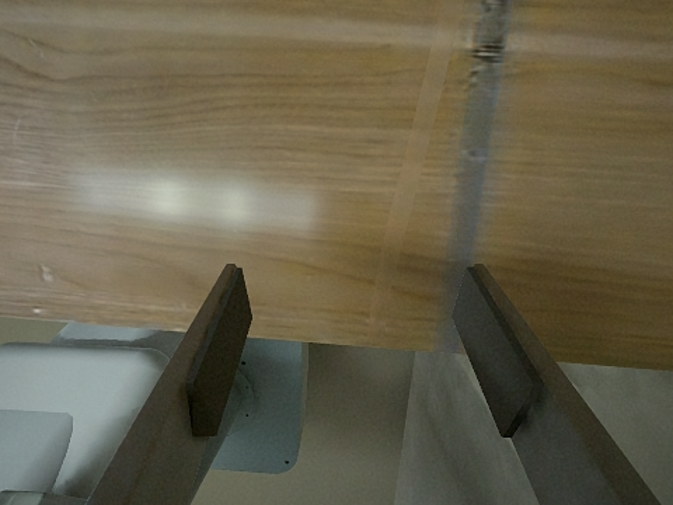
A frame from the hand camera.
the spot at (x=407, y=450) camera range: 1176mm.
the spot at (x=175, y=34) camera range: 204mm.
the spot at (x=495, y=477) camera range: 561mm.
